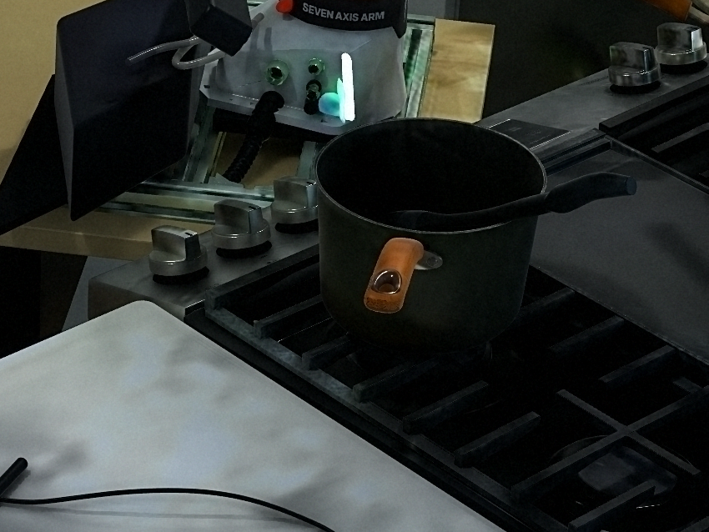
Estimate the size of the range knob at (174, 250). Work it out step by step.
Actual size: about 5.1 cm
Endpoints: (152, 248), (207, 255)
Size in the image = sqrt((207 - 152)^2 + (255 - 248)^2) = 55 px
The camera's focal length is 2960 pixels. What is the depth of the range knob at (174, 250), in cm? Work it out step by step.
Depth = focal length * actual size / size in the image = 2960 * 5.1 / 55 = 274.5 cm
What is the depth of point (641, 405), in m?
2.46
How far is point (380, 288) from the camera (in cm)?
220.4
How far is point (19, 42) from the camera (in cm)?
335.3
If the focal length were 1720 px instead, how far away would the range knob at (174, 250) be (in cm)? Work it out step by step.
Depth = focal length * actual size / size in the image = 1720 * 5.1 / 55 = 159.5 cm
